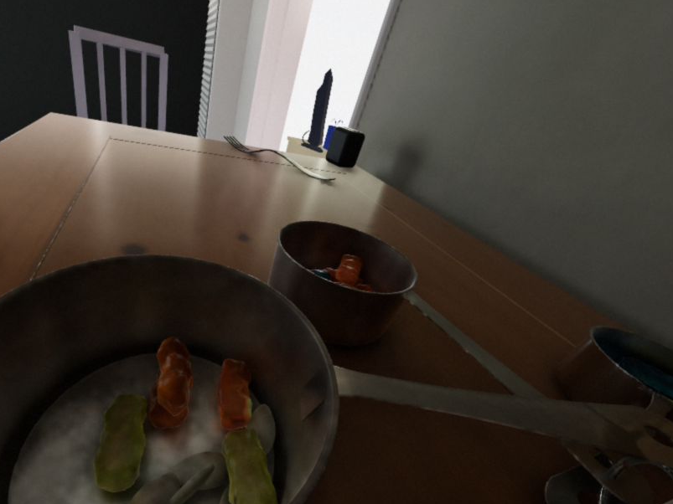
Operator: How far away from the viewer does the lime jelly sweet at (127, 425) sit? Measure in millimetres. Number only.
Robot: 71
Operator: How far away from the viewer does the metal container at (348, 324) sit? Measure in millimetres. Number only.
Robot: 143
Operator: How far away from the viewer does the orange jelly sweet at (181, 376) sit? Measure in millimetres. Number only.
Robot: 82
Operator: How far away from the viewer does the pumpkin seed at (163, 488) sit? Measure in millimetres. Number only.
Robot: 66
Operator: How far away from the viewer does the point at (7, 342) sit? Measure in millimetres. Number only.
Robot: 56
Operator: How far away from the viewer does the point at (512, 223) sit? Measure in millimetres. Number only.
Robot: 419
